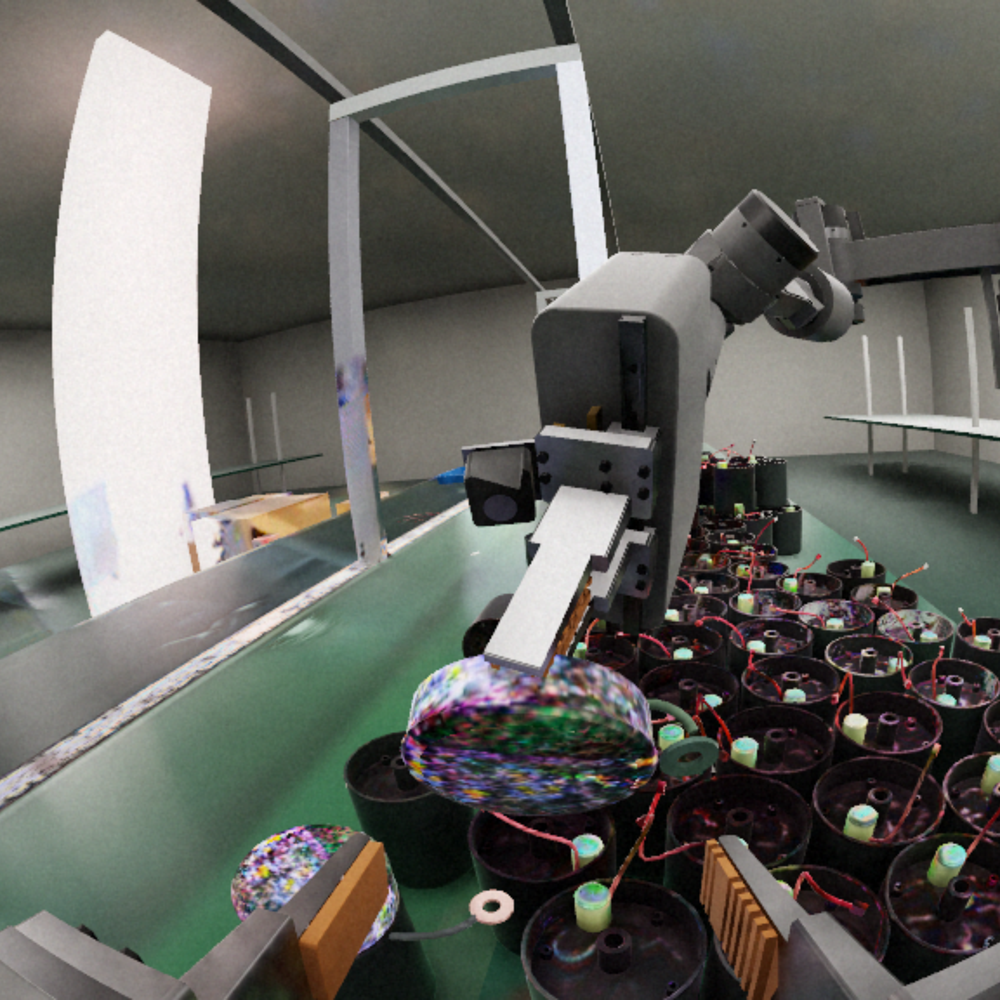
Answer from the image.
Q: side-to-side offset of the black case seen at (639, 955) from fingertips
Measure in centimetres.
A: Right: 4 centimetres.
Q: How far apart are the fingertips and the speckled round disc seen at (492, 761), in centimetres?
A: 4 centimetres.
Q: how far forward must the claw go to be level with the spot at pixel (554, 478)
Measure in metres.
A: 0.07 metres.
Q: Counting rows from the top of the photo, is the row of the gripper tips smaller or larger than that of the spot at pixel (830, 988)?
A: Smaller.
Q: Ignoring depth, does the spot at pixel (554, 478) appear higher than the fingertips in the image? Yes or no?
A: Yes.
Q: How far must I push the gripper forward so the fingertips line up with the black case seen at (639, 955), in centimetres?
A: 9 centimetres.
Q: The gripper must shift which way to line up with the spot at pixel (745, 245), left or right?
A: Right.
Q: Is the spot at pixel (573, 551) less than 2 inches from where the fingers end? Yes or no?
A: No.
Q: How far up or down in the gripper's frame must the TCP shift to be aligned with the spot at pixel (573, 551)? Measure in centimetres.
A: Up: 7 centimetres.
